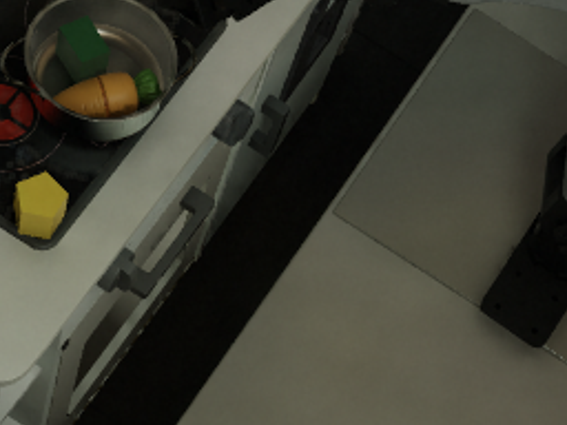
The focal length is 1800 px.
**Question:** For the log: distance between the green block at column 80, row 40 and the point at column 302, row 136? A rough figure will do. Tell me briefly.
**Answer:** 0.7 metres

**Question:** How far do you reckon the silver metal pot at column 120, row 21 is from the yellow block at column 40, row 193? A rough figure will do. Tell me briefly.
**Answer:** About 0.2 metres apart.

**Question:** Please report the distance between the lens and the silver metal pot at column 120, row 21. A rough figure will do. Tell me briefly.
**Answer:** Roughly 1.5 metres from the viewpoint.

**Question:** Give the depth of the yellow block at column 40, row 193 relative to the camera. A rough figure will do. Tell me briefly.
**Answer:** Roughly 1.4 metres.

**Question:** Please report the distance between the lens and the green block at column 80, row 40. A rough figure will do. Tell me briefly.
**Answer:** Roughly 1.5 metres.

